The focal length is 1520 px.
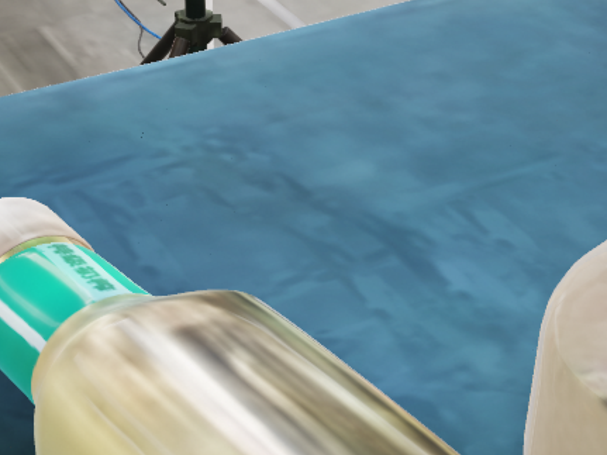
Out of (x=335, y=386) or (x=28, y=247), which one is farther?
(x=28, y=247)

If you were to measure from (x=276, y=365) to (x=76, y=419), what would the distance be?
0.143ft

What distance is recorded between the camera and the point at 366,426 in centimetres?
30.6

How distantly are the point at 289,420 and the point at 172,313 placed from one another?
45mm

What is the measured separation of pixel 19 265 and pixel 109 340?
5.7 centimetres

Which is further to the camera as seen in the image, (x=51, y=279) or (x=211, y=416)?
(x=51, y=279)

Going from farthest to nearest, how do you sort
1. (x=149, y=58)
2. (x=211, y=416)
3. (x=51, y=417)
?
(x=149, y=58) → (x=51, y=417) → (x=211, y=416)

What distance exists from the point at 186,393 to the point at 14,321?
0.071 m

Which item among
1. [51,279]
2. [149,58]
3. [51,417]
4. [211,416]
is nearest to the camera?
[211,416]

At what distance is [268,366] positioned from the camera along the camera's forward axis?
32.2 cm

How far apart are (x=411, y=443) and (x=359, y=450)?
1.1cm

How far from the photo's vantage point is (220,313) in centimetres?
33.9

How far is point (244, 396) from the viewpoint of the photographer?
1.027ft

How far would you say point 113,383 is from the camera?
1.051 feet

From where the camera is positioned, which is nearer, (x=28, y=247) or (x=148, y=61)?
(x=28, y=247)

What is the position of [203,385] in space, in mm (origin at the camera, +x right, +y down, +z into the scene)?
(-21, 33, 316)

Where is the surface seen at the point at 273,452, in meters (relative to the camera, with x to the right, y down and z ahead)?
(-0.006, 0.044, 0.299)

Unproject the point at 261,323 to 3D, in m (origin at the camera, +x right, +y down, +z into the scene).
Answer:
(-0.009, 0.021, 0.337)

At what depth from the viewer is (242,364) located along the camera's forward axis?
322mm

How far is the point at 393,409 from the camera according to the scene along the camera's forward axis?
0.315 m

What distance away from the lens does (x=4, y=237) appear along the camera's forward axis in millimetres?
386

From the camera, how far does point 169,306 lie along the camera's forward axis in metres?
0.340
